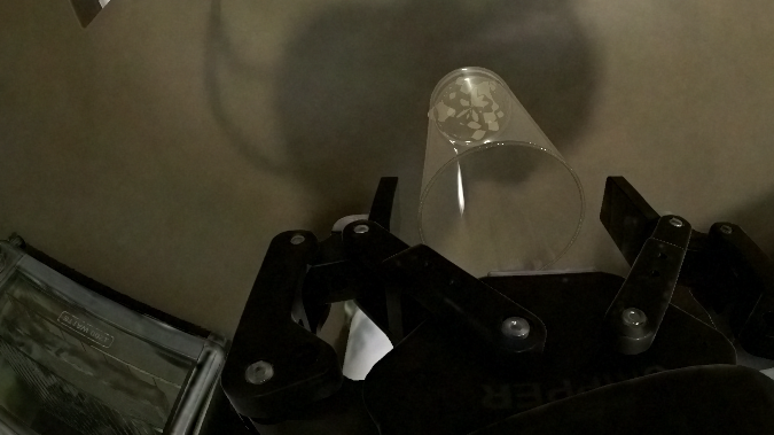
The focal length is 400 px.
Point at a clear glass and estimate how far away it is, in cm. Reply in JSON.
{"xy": [508, 224], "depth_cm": 22.0}
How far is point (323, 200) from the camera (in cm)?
34.5
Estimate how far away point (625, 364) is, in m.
0.068
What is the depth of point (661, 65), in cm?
28.6
